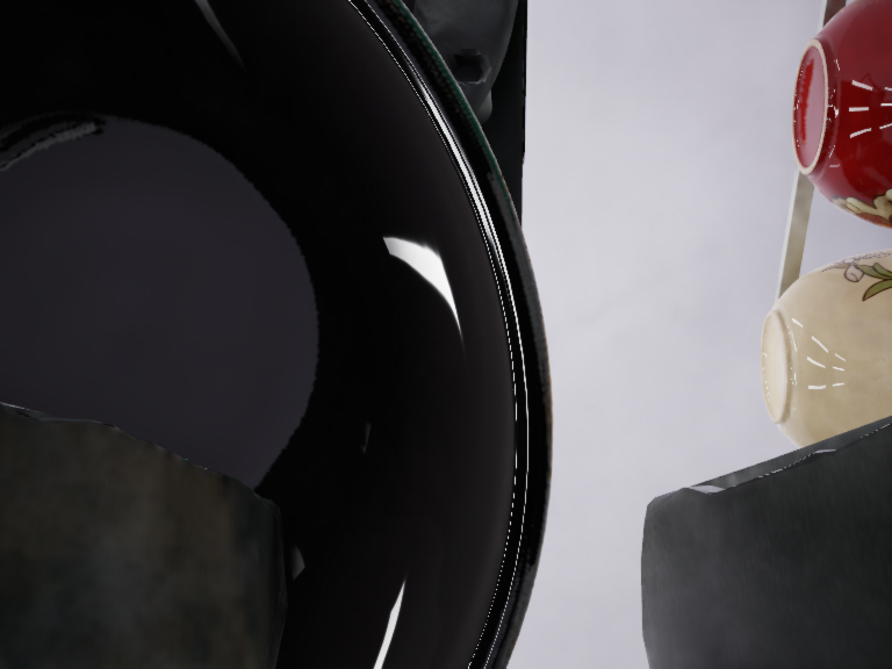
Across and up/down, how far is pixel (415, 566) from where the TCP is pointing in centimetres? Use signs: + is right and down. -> [-0.5, +3.1]
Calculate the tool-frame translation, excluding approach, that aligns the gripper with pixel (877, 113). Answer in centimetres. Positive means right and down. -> [+17.4, +7.0]
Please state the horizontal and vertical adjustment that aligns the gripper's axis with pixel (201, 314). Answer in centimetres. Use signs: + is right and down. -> [-3.4, +1.6]
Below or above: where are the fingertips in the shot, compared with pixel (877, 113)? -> below
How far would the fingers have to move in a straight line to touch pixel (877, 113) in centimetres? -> 39.1
